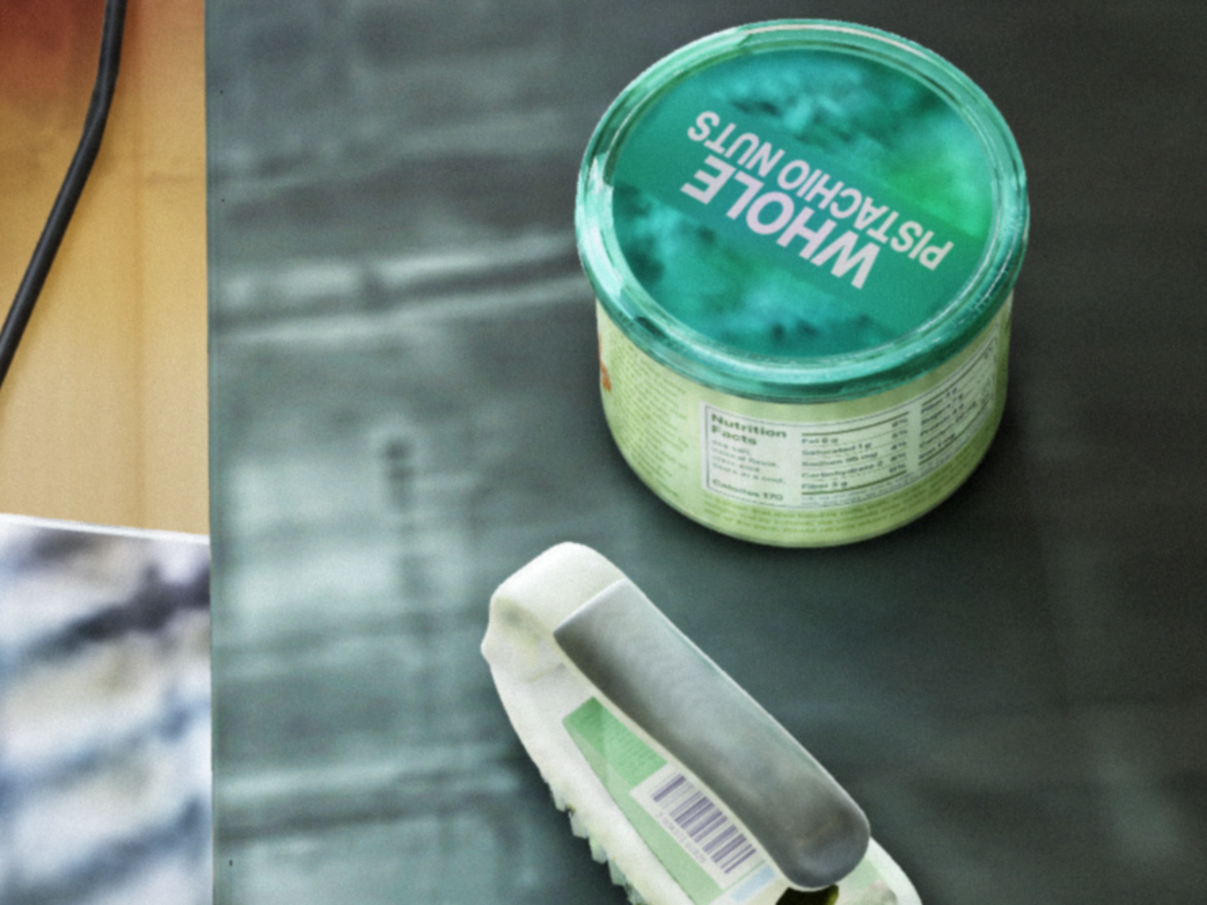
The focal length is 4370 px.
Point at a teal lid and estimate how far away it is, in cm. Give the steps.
Pixel: (822, 182)
Edges: (576, 212), (1029, 212)
Size in pixels = 1029 - 576 = 453 px
Real size ≈ 8.8 cm
Distance from the camera = focal length × real size / size in pixels = 4370 × 8.8 / 453 = 84.9 cm
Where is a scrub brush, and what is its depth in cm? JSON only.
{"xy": [637, 753], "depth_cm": 82.5}
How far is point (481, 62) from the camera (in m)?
0.949
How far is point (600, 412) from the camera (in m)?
0.900
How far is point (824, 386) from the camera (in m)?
0.826
